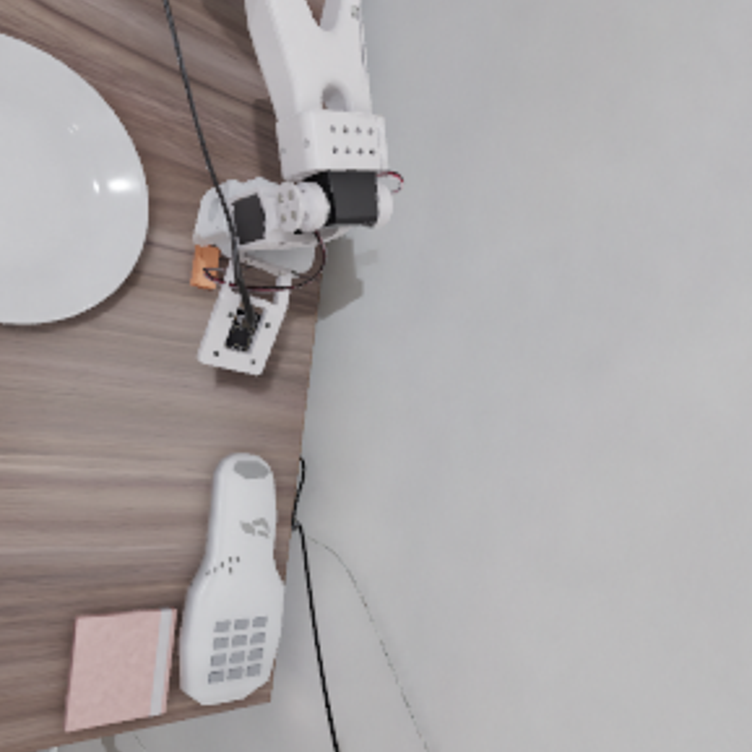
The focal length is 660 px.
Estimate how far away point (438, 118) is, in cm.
50.3
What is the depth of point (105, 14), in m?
0.454
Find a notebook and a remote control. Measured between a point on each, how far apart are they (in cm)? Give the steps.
Notebook: pixel (120, 680), depth ≈ 50.1 cm
Remote control: pixel (214, 610), depth ≈ 53.0 cm
Gap across the image ≈ 7.9 cm
Depth gap = 53.0 - 50.1 = 2.9 cm
Distance = √(gap across the image² + depth gap²) = √(7.9² + 2.9²) = 8.4 cm
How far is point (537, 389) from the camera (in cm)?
41.4
